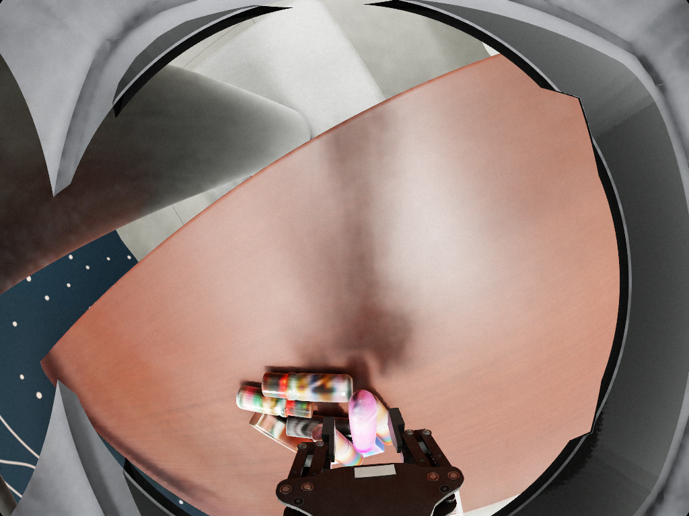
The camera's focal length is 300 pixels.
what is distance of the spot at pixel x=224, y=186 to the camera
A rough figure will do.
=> 0.66 metres.
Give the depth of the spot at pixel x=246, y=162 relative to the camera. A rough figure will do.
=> 0.30 metres.
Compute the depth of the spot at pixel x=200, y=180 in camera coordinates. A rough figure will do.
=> 0.22 metres.
